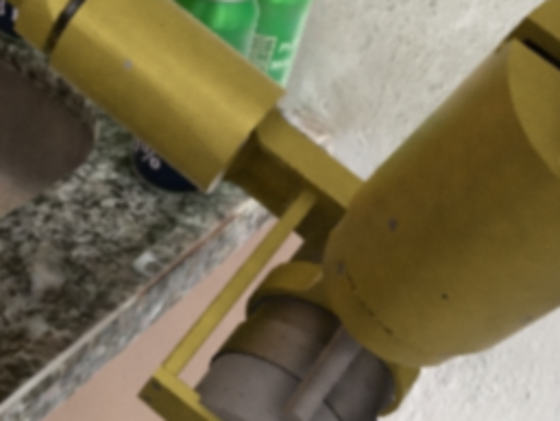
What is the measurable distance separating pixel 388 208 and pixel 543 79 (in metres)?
0.08

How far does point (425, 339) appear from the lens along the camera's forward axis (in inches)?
17.66

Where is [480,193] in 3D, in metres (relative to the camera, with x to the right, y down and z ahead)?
(0.062, -0.006, 0.378)

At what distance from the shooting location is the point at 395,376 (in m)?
0.54

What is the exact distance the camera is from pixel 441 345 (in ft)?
1.48

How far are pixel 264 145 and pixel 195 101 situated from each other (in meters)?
0.04

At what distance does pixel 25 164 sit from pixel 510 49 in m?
0.66

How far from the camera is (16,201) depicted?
97.6 centimetres

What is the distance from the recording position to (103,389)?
1158 mm

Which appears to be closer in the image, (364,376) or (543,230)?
(543,230)

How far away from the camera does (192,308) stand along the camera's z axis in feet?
3.44

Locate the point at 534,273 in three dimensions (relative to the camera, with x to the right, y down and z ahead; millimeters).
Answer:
(81, 20, 389)

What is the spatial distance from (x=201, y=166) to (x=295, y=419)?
145 mm

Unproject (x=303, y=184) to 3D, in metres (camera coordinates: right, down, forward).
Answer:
(0.011, -0.013, 0.580)

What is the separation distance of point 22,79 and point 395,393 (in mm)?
506

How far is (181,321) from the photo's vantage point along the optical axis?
41.84 inches

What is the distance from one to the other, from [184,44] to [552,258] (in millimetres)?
253

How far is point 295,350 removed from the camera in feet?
1.70

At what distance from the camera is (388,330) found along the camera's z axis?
46.4 centimetres
